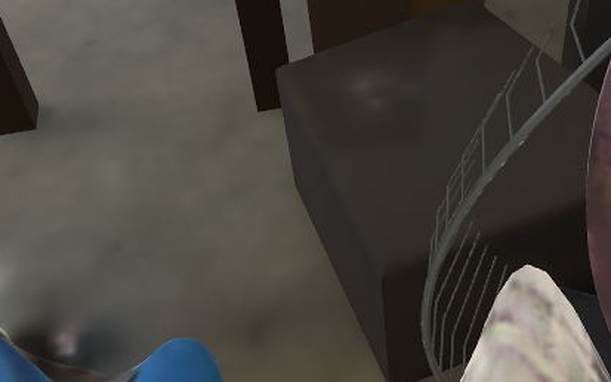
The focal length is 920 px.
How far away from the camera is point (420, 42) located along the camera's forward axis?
0.736 meters

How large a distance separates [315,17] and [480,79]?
0.201 metres

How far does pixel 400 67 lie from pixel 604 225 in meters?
0.464

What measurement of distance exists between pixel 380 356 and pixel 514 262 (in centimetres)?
12.7

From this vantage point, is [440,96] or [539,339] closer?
[539,339]

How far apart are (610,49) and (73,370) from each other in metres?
0.538

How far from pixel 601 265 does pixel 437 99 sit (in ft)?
1.393

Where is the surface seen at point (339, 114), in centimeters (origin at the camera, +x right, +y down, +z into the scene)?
(2.6, -5.7, 69.0)

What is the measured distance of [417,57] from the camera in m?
0.724

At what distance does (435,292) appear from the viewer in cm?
62.5

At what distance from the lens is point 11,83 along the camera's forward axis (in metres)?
0.907

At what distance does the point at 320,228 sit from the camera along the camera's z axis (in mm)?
781

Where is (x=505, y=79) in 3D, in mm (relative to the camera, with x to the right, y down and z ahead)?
(152, -85, 696)

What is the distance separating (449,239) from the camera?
281mm

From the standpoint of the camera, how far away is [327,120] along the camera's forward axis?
0.687 metres

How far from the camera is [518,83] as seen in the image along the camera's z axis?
691 mm

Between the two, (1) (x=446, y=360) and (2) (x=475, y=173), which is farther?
(1) (x=446, y=360)

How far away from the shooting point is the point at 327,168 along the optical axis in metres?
0.661

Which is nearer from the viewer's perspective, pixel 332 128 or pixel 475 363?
pixel 475 363

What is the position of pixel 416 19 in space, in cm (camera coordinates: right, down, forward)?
(9.2, -14.1, 75.6)

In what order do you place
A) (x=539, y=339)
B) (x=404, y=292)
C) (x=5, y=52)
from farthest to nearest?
(x=5, y=52) → (x=404, y=292) → (x=539, y=339)

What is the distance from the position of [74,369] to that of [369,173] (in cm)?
26.1

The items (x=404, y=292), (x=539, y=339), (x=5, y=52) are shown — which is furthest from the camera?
(x=5, y=52)
